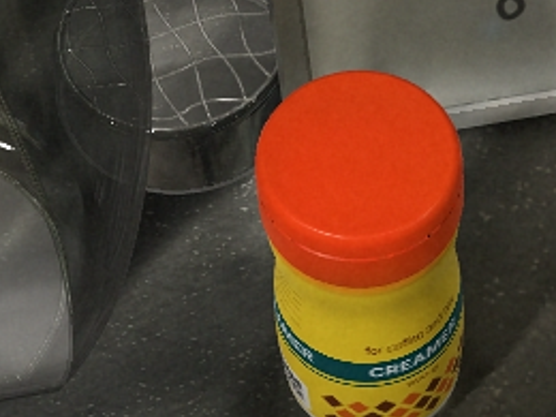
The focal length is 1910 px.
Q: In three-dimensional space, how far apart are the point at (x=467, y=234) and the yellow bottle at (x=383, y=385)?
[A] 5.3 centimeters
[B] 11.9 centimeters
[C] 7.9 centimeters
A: [B]
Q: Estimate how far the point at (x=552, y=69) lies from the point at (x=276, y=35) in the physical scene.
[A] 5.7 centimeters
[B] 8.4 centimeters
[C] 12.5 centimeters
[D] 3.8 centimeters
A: [C]
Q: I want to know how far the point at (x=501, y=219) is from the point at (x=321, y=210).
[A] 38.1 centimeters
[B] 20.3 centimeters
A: [B]
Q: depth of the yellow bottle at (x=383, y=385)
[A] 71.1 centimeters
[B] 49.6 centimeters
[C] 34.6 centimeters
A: [A]
